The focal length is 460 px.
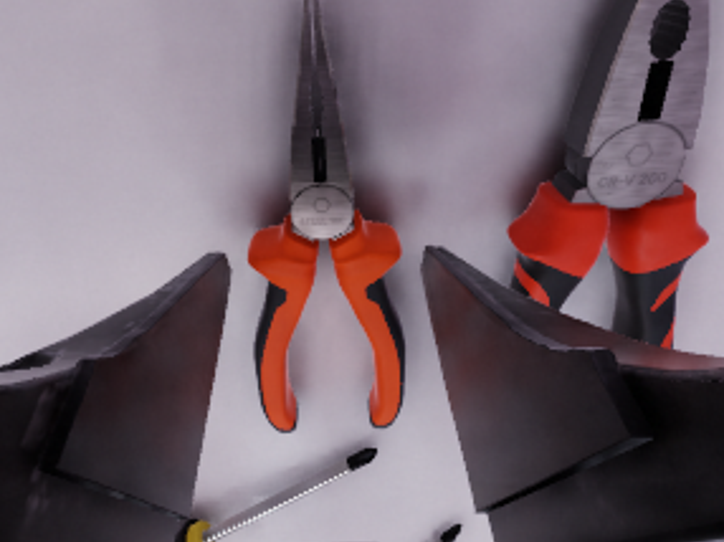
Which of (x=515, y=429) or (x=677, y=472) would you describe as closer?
(x=677, y=472)

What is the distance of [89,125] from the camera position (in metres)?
0.128

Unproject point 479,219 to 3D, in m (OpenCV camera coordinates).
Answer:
(0.039, -0.019, 0.161)

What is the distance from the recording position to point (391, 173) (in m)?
0.147

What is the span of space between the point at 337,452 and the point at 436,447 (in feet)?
0.152

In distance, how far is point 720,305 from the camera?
0.638 feet

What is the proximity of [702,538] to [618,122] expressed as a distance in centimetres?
10.2

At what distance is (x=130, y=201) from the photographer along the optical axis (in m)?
0.145

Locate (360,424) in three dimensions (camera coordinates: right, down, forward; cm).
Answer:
(-0.2, 6.5, 22.3)

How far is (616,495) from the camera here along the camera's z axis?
0.224ft

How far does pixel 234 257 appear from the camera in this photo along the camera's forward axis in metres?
0.162

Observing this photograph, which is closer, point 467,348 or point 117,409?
point 117,409

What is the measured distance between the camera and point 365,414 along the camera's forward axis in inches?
8.61

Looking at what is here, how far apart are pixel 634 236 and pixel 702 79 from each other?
47mm

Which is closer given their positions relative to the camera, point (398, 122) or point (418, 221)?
point (398, 122)

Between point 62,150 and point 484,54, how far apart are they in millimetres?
130

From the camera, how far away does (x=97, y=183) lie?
0.460 feet

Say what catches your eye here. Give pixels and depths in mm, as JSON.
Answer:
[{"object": "orange long nose pliers", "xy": [360, 287], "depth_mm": 151}]
